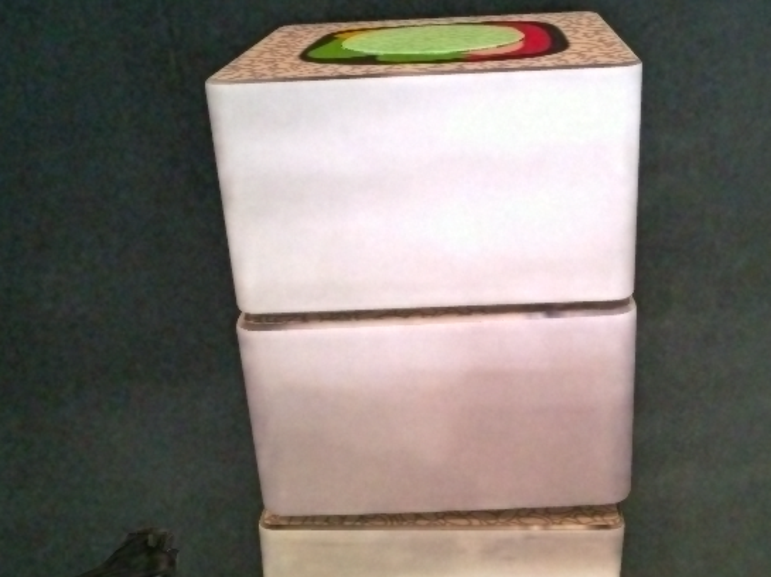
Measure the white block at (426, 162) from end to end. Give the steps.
True span ≈ 3.6 cm
Endpoints: (218, 170), (639, 155)
Span in pixels = √((639 − 218)² + (170 − 155)²) = 421 px
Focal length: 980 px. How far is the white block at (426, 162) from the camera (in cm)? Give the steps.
Depth = focal length × true span ÷ span in pixels = 980 × 3.6 ÷ 421 = 8.4 cm
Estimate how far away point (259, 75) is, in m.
0.083
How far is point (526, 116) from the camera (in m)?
0.082
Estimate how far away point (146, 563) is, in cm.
8.9
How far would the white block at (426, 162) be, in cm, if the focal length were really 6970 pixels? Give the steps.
Depth = focal length × true span ÷ span in pixels = 6970 × 3.6 ÷ 421 = 59.6 cm
